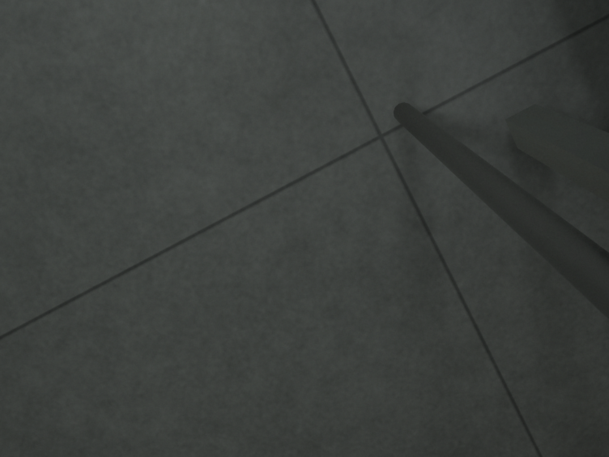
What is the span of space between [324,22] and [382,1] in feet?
0.207

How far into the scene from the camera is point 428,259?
812 millimetres

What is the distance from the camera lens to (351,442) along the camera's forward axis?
88.4cm

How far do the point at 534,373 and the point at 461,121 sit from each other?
334 mm

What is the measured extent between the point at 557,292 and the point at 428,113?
27.2 cm

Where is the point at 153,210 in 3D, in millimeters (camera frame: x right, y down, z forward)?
(-167, -20, 776)

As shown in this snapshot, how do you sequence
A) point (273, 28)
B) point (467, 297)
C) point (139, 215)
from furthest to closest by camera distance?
point (467, 297), point (139, 215), point (273, 28)

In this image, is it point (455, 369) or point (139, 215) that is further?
point (455, 369)

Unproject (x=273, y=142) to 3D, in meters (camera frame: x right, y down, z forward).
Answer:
(-0.034, -0.093, 0.759)

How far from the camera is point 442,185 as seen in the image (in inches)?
30.89

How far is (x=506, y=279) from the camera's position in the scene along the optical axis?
2.708 feet

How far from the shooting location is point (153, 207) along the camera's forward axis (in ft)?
2.542

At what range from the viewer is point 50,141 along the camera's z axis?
74.6 centimetres

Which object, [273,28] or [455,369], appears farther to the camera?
[455,369]

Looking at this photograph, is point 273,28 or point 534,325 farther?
point 534,325

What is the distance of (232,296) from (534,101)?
40.1 centimetres

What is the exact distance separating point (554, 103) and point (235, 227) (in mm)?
375

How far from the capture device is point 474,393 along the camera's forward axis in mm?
872

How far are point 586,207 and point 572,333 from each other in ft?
0.522

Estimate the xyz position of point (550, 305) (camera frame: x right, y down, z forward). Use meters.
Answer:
(0.293, 0.091, 0.839)

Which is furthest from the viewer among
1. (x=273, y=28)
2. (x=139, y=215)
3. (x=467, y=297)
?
(x=467, y=297)

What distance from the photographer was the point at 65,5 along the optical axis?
70.4 cm

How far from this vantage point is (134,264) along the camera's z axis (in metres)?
0.794
